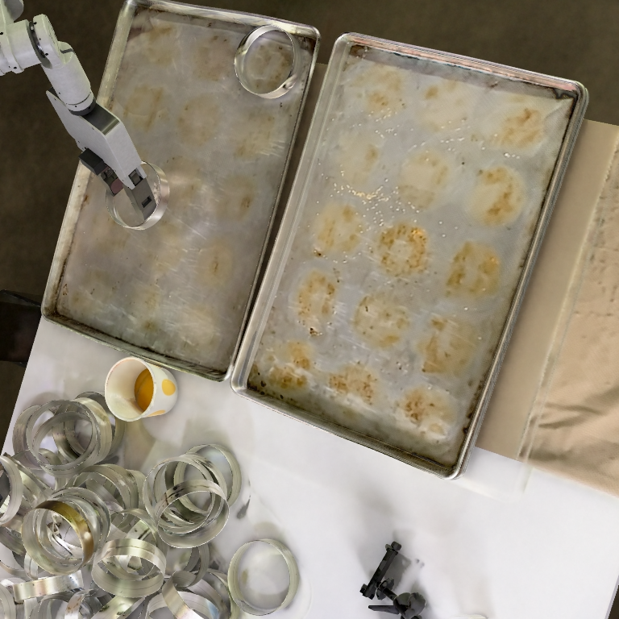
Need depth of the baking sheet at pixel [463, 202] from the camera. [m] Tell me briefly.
Depth: 1.84 metres.
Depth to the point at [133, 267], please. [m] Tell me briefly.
Close to 2.17 metres.
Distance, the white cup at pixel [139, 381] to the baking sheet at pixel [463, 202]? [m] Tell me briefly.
The distance is about 0.71 metres.
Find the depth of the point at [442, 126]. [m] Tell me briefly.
Its depth is about 1.87 metres.
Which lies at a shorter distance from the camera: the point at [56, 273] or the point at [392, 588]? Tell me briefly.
The point at [392, 588], by the look of it.
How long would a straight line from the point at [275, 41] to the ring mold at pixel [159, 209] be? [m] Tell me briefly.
The distance is about 0.37 metres.
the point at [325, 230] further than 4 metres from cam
no
